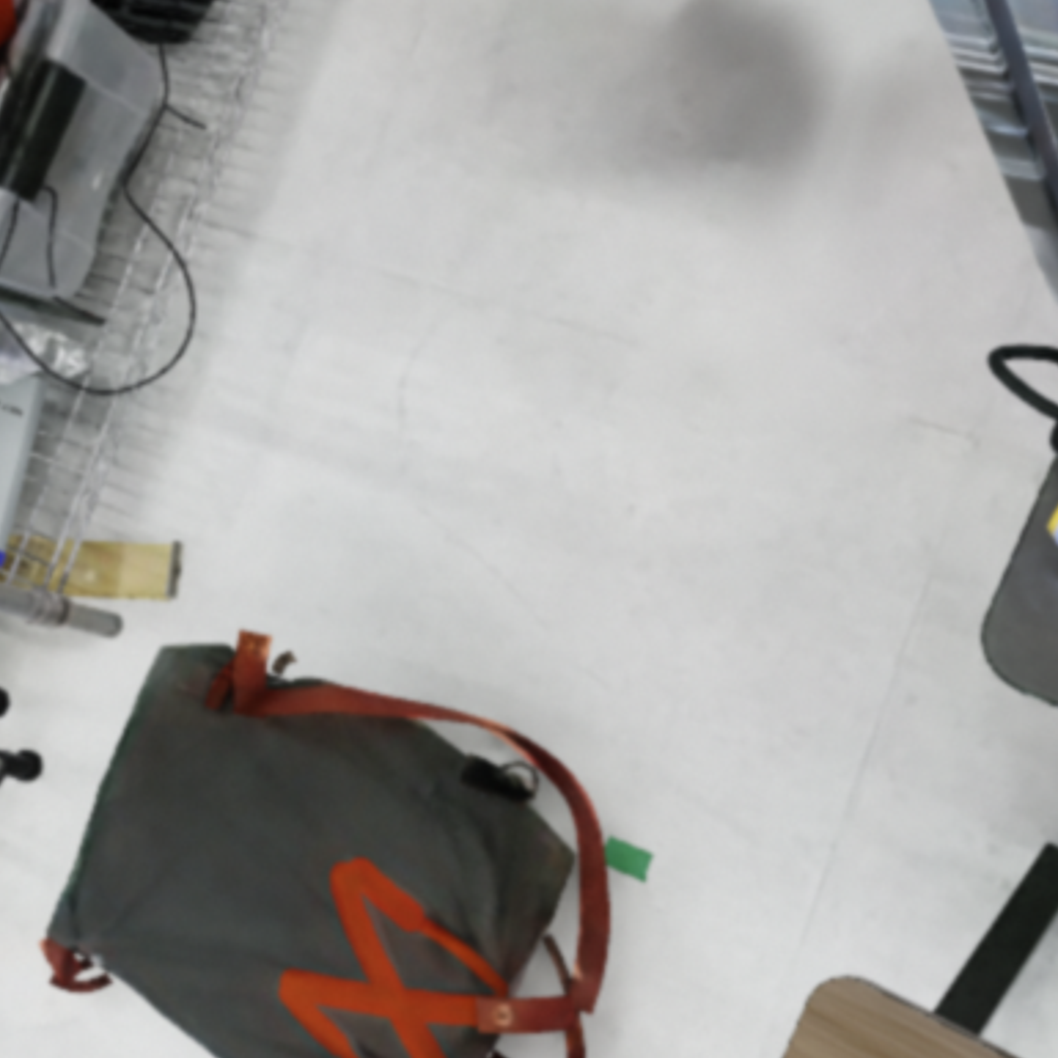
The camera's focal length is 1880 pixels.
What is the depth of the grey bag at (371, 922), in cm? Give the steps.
True size ≈ 43.9 cm
Edges: (91, 814), (593, 1008)
Apparent size = √((593 − 91)² + (1008 − 814)²) = 538 px
Depth = focal length × true size / apparent size = 1880 × 43.9 / 538 = 153.4 cm
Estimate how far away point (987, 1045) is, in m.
0.703
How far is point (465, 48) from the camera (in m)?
1.754
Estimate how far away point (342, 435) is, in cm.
171.3
